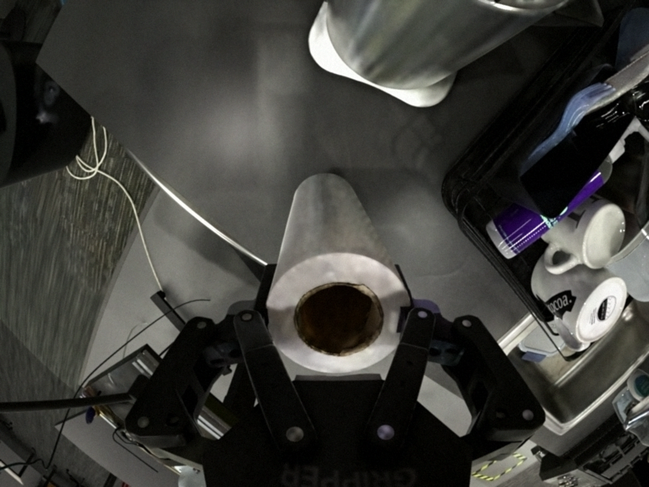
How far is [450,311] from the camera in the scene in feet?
1.377

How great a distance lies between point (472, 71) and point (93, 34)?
503mm

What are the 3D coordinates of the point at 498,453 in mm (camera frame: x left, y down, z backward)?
(-61, 73, -79)

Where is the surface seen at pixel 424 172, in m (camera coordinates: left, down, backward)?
(-0.117, -0.083, -0.349)

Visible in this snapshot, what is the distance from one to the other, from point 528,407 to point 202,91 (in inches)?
15.58

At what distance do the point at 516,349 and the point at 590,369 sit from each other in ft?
1.051

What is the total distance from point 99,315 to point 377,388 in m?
2.038

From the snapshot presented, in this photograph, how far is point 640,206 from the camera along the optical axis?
17.8cm

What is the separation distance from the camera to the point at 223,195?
0.366m

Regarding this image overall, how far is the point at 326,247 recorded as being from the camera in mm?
128

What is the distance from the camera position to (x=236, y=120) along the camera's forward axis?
332 mm

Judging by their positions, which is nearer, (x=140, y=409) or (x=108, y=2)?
(x=140, y=409)

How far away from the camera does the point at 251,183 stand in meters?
0.360

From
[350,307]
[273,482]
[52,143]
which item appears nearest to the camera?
[273,482]

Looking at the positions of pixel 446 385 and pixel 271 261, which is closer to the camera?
pixel 271 261

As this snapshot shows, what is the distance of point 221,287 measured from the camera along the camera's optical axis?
141.5 centimetres

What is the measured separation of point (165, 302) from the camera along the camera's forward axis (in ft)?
4.517
